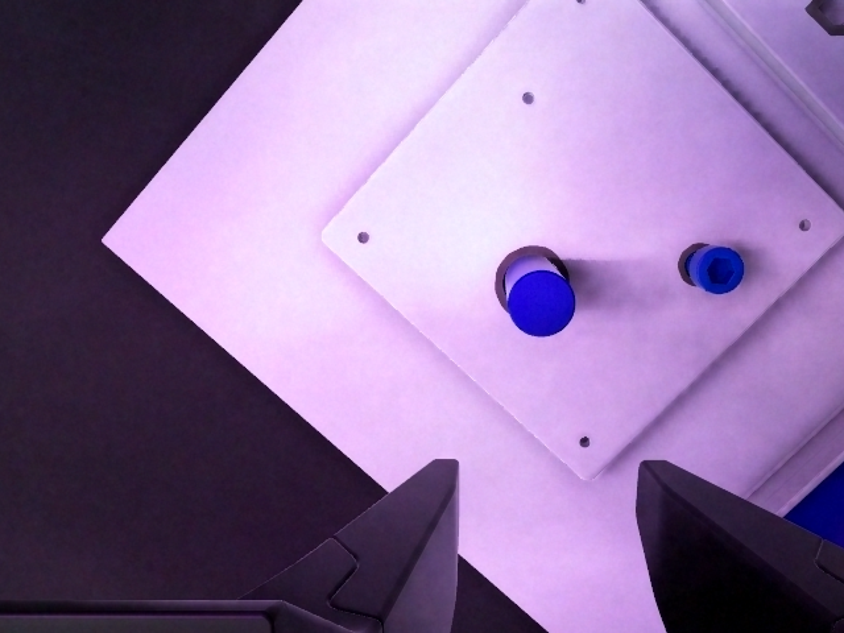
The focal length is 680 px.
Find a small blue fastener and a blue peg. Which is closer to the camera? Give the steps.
Small blue fastener: at (708, 267), depth ≈ 18.5 cm
Blue peg: at (541, 284), depth ≈ 15.9 cm
Compare the depths: 15.9 < 18.5
Answer: blue peg
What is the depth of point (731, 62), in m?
0.198
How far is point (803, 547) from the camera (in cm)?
7.3
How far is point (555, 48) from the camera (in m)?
0.189
